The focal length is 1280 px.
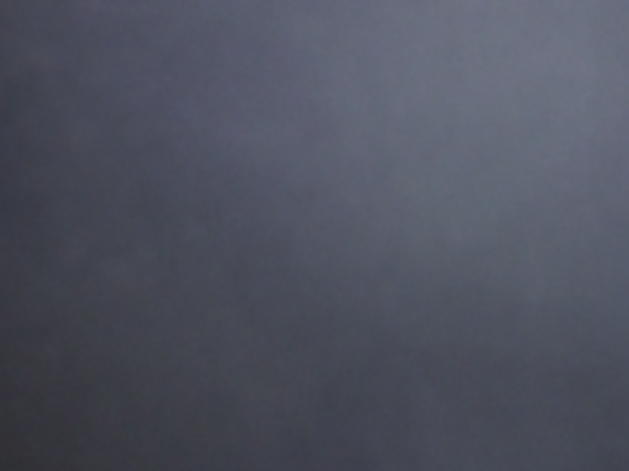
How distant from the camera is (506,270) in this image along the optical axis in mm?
113

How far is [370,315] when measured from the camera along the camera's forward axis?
0.111 meters

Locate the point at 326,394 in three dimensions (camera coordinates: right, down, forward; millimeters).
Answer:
(1, 14, 112)

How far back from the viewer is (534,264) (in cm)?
11.2

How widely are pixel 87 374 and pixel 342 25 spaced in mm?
31

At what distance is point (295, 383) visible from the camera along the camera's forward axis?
0.109 meters

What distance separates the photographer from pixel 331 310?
0.108 metres

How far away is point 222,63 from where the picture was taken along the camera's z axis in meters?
0.091

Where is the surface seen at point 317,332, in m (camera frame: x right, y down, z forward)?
(0.000, 0.008, 0.108)

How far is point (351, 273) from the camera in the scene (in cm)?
10.7

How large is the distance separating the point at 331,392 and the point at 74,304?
1.32 inches

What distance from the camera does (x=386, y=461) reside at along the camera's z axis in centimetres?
12.1

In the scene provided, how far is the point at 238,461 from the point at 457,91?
35mm

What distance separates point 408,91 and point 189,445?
0.106 feet

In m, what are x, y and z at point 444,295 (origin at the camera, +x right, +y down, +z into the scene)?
(0.011, 0.005, 0.113)

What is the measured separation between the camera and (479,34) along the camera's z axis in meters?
0.099

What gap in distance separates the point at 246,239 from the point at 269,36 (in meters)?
0.016
